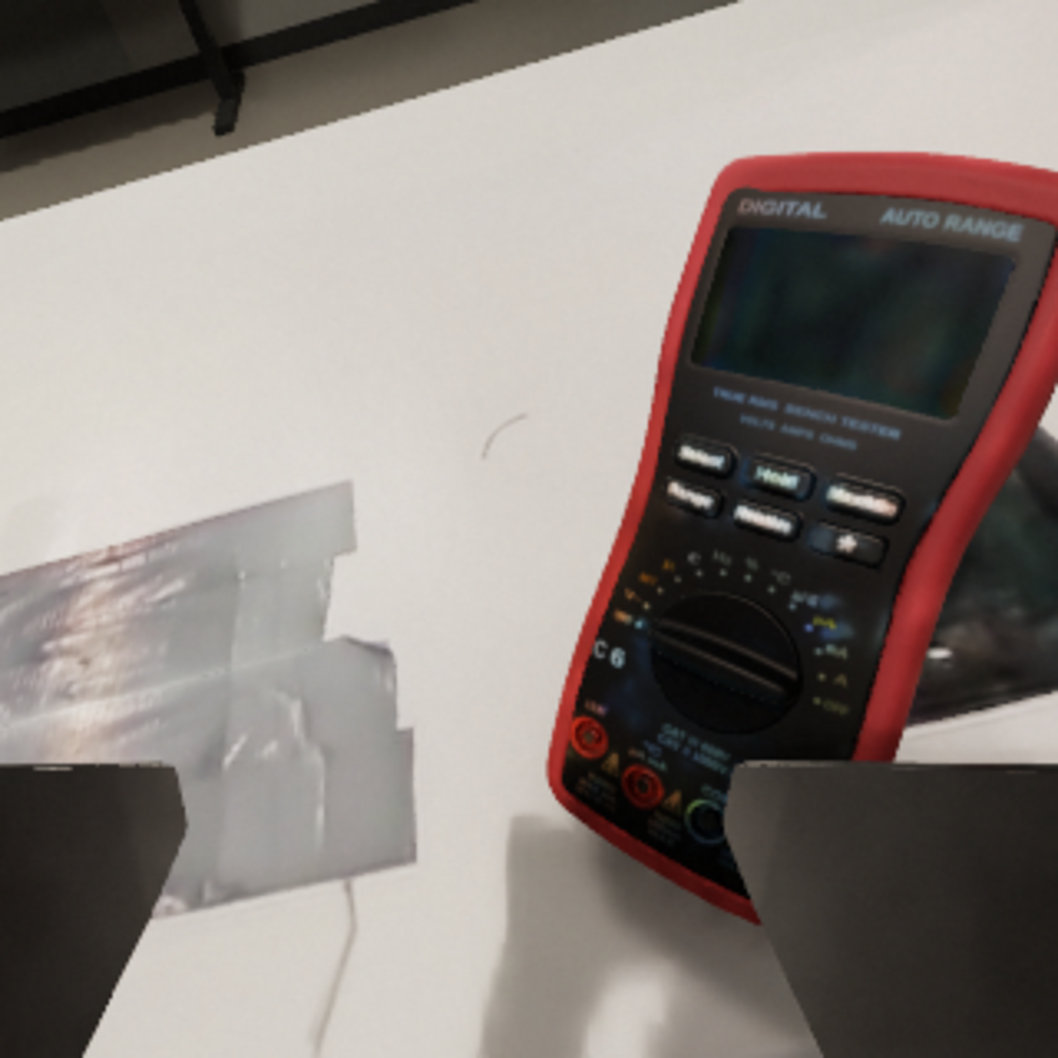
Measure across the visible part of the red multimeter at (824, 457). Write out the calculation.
True span ≈ 17.5 cm
Endpoints: (676, 885), (931, 152)
Span in pixels = √((931 - 676)² + (885 - 152)²) = 776 px
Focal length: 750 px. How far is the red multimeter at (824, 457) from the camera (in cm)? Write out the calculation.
Depth = focal length · true span / span in pixels = 750 · 17.5 / 776 = 16.9 cm
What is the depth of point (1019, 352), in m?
0.14
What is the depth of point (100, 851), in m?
0.08
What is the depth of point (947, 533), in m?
0.15
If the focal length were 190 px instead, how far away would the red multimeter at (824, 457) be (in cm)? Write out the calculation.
Depth = focal length · true span / span in pixels = 190 · 17.5 / 776 = 4.3 cm
